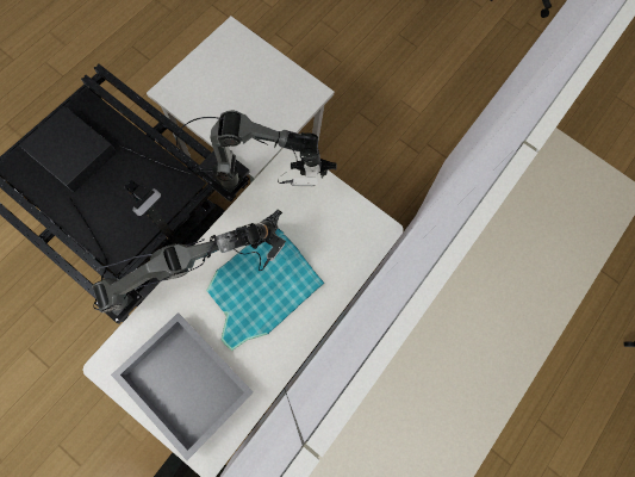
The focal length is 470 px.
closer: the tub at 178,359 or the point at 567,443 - The tub at 178,359.
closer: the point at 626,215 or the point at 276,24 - The point at 626,215.
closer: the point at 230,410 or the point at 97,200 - The point at 230,410.
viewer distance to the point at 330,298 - 177 centimetres.
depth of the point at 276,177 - 189 centimetres.
